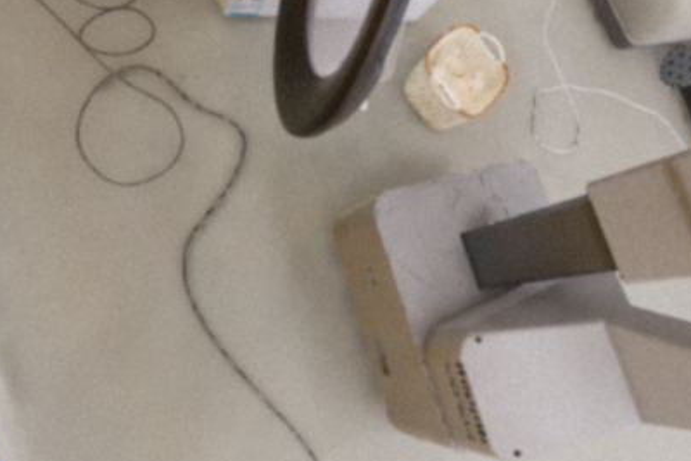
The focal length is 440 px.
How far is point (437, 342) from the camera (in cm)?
76.8
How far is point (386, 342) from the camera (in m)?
0.880
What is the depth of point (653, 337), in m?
0.651
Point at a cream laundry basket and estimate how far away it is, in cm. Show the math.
Location: (496, 92)
Endpoints: (421, 115), (497, 39)
Size in the image = √((497 − 421)² + (115 − 39)²) = 107 px
Actual size ≈ 32.3 cm
Distance = focal length × actual size ÷ size in the image = 440 × 32.3 ÷ 107 = 132.8 cm
